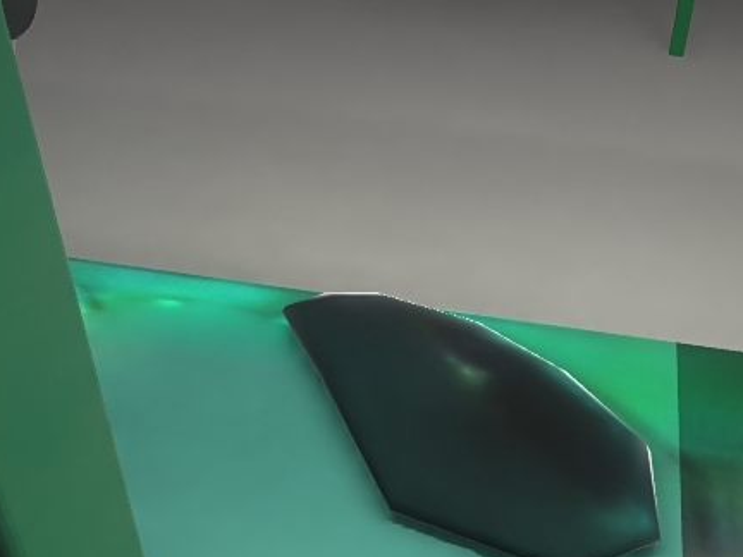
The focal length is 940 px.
How long would the black faceted slab be if I held it up to a ruler (inches)?
=> 8.0 inches or so.
In this picture, how far from the camera is the black faceted slab (inches)?
=> 19.2 inches or so.
